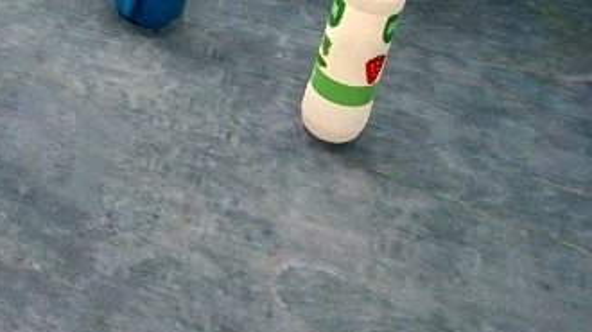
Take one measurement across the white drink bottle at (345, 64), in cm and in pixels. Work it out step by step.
Actual size ≈ 3.5 cm
Edge pixels: (317, 55), (380, 75)
Size in pixels = √((380 - 317)² + (75 - 55)²) = 66 px
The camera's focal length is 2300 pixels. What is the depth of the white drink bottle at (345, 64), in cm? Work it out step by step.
Distance = focal length · actual size / size in pixels = 2300 · 3.5 / 66 = 122.0 cm
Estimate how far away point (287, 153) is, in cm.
123.4
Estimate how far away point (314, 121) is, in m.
1.24
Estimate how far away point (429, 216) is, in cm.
121.6
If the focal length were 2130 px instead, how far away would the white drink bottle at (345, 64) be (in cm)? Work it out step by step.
Distance = focal length · actual size / size in pixels = 2130 · 3.5 / 66 = 113.0 cm
